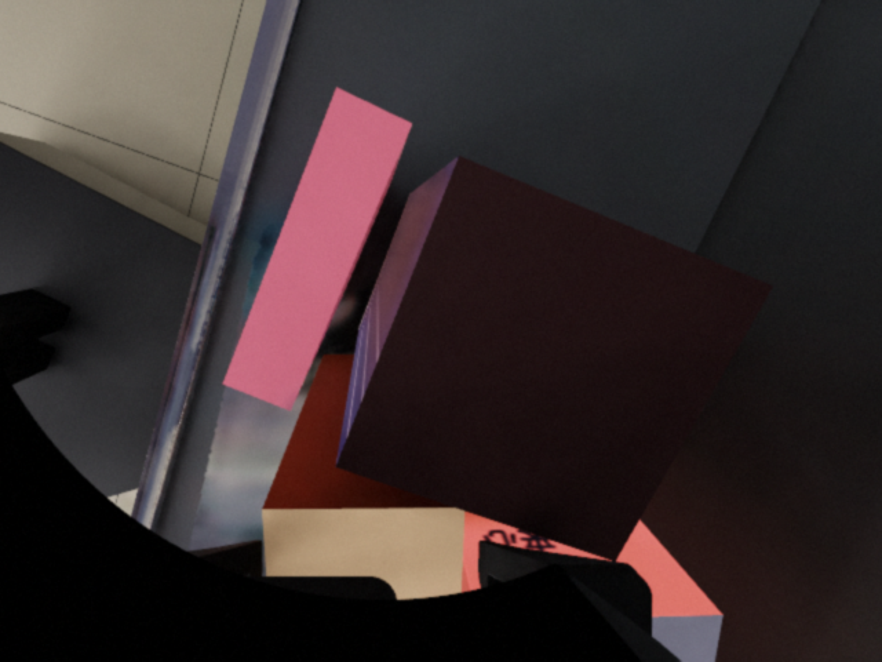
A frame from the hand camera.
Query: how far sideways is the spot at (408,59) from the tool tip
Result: 21 mm to the right
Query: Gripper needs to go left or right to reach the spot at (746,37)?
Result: Right
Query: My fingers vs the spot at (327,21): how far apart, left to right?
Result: 31 mm to the left
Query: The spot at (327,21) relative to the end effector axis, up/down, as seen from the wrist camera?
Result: 278 mm up
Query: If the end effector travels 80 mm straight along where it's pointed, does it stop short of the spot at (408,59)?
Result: Yes
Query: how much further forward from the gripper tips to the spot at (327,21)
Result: 128 mm
